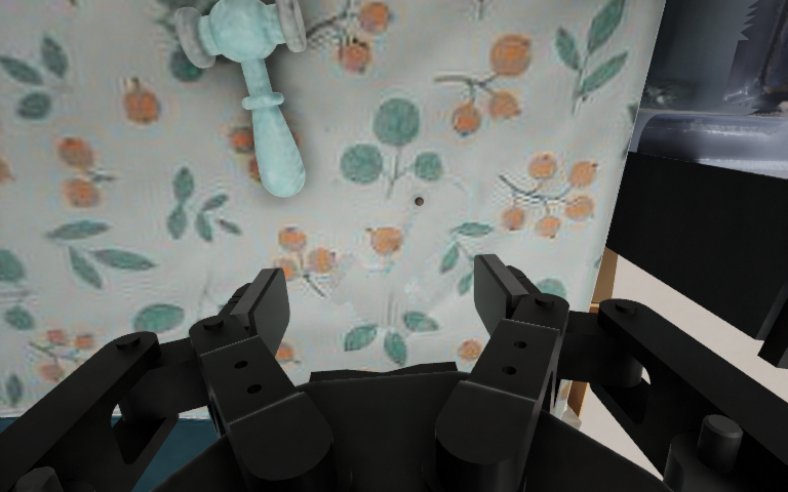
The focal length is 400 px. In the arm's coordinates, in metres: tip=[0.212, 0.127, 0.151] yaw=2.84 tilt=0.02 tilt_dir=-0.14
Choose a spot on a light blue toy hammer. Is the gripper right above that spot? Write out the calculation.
Light blue toy hammer: at (202, 38)
Going straight down, the gripper lands at: (381, 193)
Error right in the image ≈ -0.101 m
Error up in the image ≈ 0.108 m
Image right, in the arm's axes = (cos(yaw), sin(yaw)) = (cos(2.84), sin(2.84)) = (-0.955, 0.297)
Image up, in the arm's axes = (-sin(yaw), cos(yaw)) = (-0.297, -0.955)
Move = error right × image right + error up × image up = -0.101 × (-0.955, 0.297) + 0.108 × (-0.297, -0.955) = (0.064, -0.133) m
New position = tip + move = (0.212, 0.127) + (0.064, -0.133) = (0.276, -0.006) m
Length of the move = √(0.064² + (-0.133)²) = 0.148 m
Lined up (within 0.02 m)? 0.148 ≥ 0.02, so no
